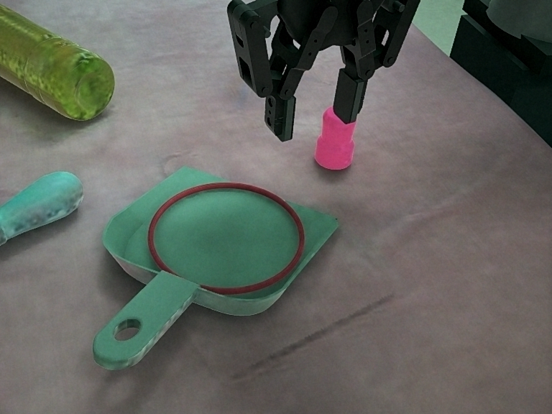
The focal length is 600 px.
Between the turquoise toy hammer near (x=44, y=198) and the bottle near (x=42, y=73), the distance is 6 in.
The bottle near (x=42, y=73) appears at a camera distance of 20 in.
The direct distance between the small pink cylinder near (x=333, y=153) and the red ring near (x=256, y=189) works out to 3 in.
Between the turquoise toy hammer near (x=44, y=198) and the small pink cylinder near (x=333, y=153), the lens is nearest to the turquoise toy hammer.
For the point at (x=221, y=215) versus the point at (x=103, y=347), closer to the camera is the point at (x=103, y=347).
